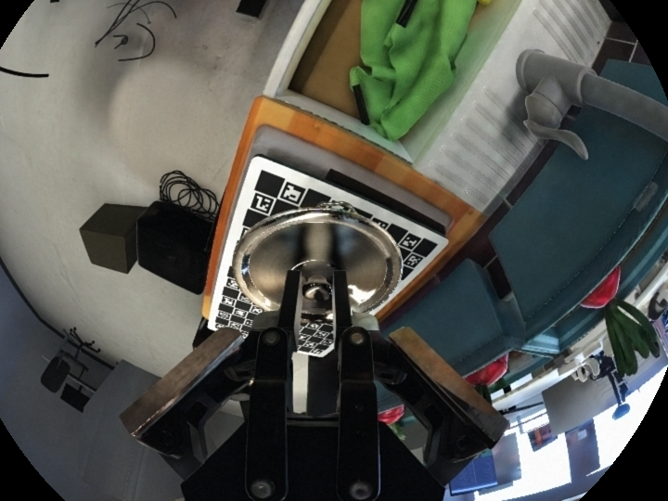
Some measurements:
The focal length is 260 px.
What's the sideways correction so the jaws line up with the green cloth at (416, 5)?
A: left by 10.0 centimeters
B: right by 10.0 centimeters
B: right by 10.0 centimeters
Would a move to the left bring the gripper in line with the faucet handle at (548, 119)?
A: No
B: Yes
A: No
Estimate how much forward motion is left before the fingertips draw even with the green cloth.
A: 12.0 centimeters
B: 39.8 centimeters
C: 17.9 centimeters
D: 26.7 centimeters
C: 17.9 centimeters
